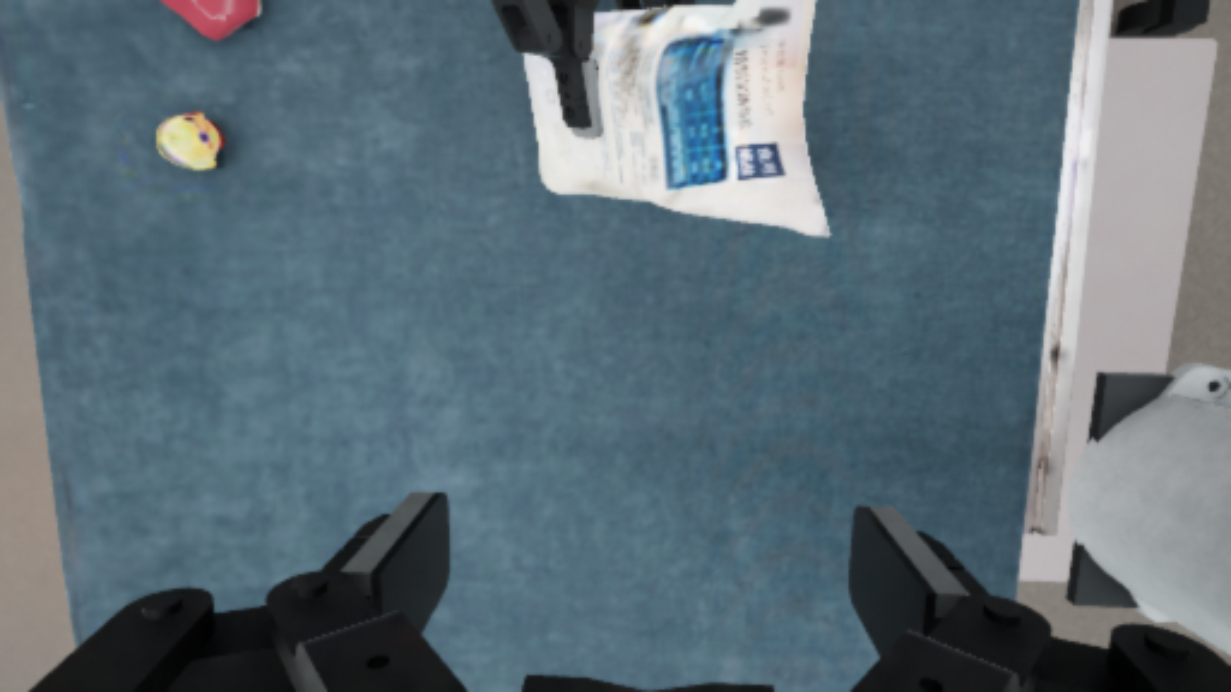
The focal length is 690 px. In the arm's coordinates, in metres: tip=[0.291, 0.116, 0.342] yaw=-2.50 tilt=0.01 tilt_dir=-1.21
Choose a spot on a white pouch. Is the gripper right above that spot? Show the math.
White pouch: at (693, 99)
Going straight down, the gripper lands at: (647, 323)
Gap right in the picture ≈ 0.019 m
Gap up in the picture ≈ 0.123 m
Picture right, in the arm's axes = (cos(yaw), sin(yaw)) = (cos(-2.50), sin(-2.50)) = (-0.801, -0.598)
Picture up, in the arm's axes = (-sin(yaw), cos(yaw)) = (0.598, -0.801)
Move = gap right × picture right + gap up × picture up = 0.019 × (-0.801, -0.598) + 0.123 × (0.598, -0.801) = (0.058, -0.110) m
Goal = tip + move = (0.291, 0.116) + (0.058, -0.110) = (0.349, 0.006) m
Distance to move = √(0.058² + (-0.110)²) = 0.124 m
Lined up (within 0.02 m)? 0.124 ≥ 0.02, so no
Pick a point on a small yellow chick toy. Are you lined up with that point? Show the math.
Small yellow chick toy: at (198, 147)
Going straight down, the gripper lands at: (647, 323)
Gap right in the picture ≈ -0.296 m
Gap up in the picture ≈ 0.115 m
Picture right, in the arm's axes = (cos(yaw), sin(yaw)) = (cos(-2.50), sin(-2.50)) = (-0.801, -0.598)
Picture up, in the arm's axes = (-sin(yaw), cos(yaw)) = (0.598, -0.801)
Move = gap right × picture right + gap up × picture up = -0.296 × (-0.801, -0.598) + 0.115 × (0.598, -0.801) = (0.306, 0.085) m
Goal = tip + move = (0.291, 0.116) + (0.306, 0.085) = (0.597, 0.201) m
Distance to move = √(0.306² + 0.085²) = 0.318 m
Lined up (within 0.02 m)? 0.318 ≥ 0.02, so no
